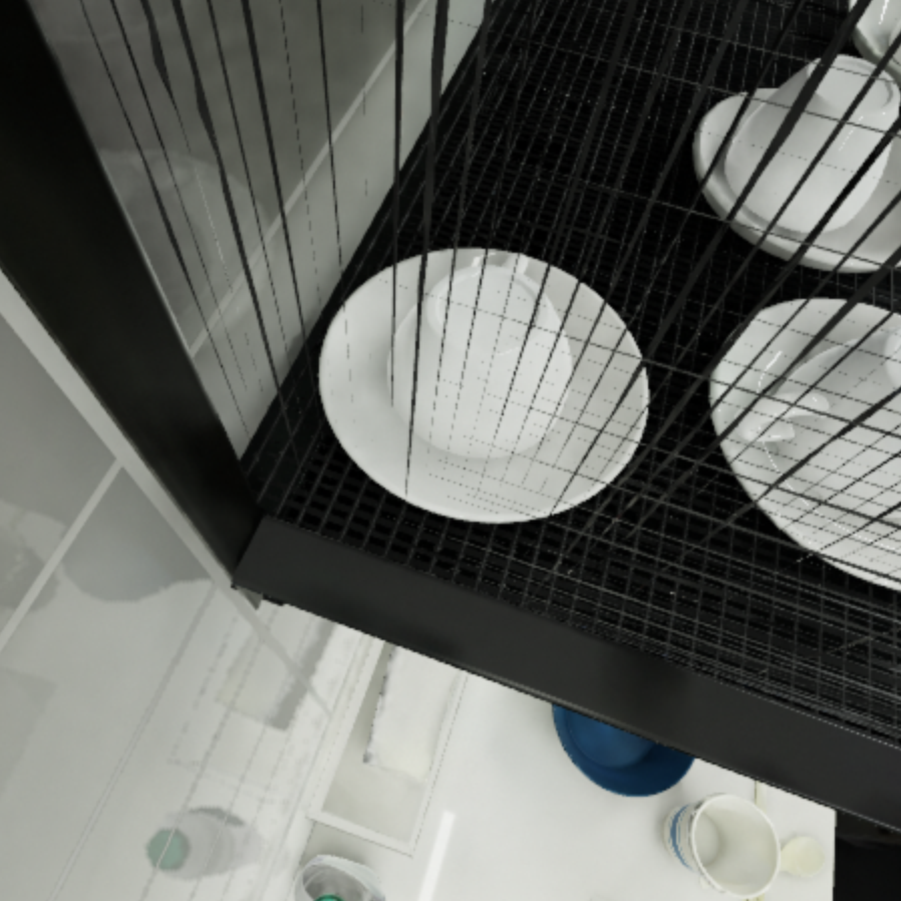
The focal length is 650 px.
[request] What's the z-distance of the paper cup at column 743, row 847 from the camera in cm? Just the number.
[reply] 69.5
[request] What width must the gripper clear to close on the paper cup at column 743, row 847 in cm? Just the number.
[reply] 11.8
